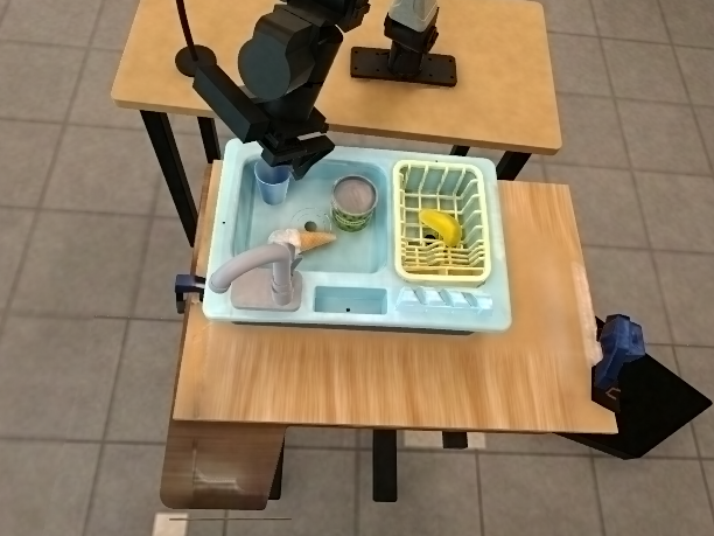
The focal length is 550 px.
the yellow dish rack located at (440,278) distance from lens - 713 mm
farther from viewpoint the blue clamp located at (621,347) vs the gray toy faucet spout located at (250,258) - the blue clamp
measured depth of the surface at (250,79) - 508 mm
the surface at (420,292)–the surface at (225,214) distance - 278 mm
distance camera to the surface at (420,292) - 700 mm
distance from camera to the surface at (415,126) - 961 mm
